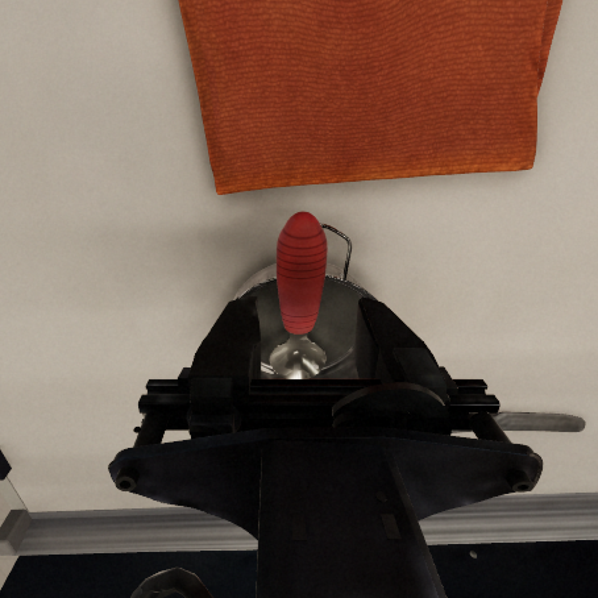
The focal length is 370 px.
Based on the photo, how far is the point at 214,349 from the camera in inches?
4.29

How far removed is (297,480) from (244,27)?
0.537 feet

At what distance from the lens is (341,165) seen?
17.7cm

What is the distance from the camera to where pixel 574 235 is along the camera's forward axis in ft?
0.699

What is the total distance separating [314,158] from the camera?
175 millimetres

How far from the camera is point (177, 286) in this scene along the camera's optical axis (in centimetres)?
21.9

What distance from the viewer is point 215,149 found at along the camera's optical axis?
0.168 m

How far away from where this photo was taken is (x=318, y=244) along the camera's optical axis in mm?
153

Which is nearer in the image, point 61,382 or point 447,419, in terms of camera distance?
point 447,419

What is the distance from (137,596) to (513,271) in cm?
22.6

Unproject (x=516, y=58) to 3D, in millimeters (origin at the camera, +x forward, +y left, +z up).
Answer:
(156, -92, 103)

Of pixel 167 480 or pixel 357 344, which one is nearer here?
pixel 167 480

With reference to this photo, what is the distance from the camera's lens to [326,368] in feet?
0.834

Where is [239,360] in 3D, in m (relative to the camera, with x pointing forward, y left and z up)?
(0.105, 0.017, -0.017)

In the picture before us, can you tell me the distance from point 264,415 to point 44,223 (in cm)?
17.1

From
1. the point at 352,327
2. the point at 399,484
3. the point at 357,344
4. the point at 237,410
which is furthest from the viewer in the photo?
the point at 352,327

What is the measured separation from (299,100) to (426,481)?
0.150m
